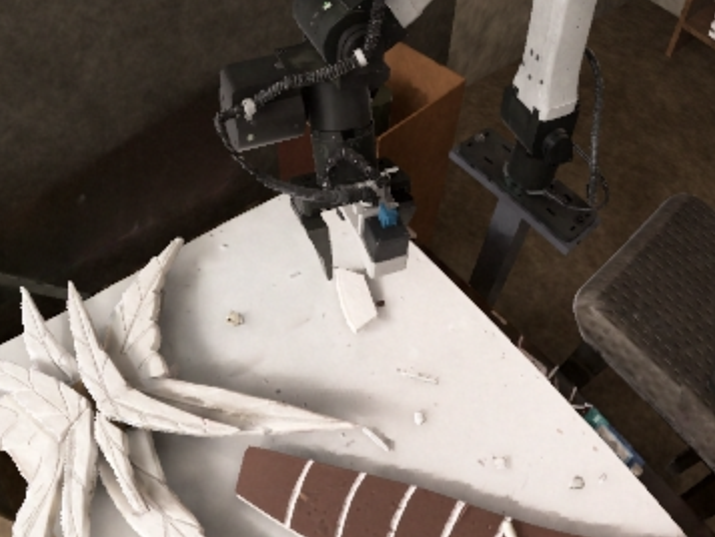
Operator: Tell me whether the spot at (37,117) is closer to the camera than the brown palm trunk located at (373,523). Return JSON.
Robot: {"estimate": false}
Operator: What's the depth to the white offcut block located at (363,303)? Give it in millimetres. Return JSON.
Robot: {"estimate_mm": 619}
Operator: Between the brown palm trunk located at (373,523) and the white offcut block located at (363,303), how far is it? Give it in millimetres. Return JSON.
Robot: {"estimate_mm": 232}
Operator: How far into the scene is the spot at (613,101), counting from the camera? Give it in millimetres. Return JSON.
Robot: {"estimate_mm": 1748}
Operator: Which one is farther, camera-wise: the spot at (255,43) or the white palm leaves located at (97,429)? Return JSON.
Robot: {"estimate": "spot at (255,43)"}
